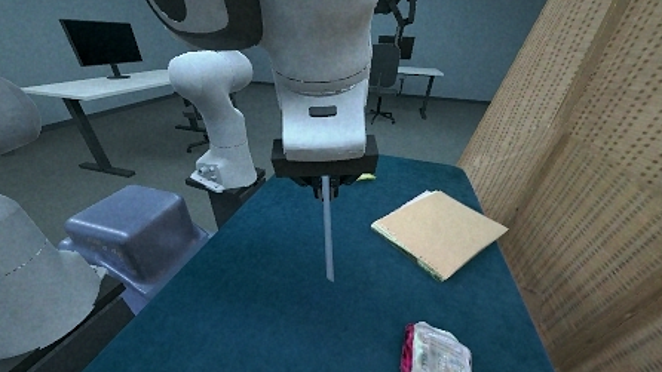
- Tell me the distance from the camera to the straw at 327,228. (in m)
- 0.366 metres.
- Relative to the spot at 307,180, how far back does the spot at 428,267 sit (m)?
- 0.199 metres.
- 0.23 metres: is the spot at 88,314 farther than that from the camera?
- Yes.
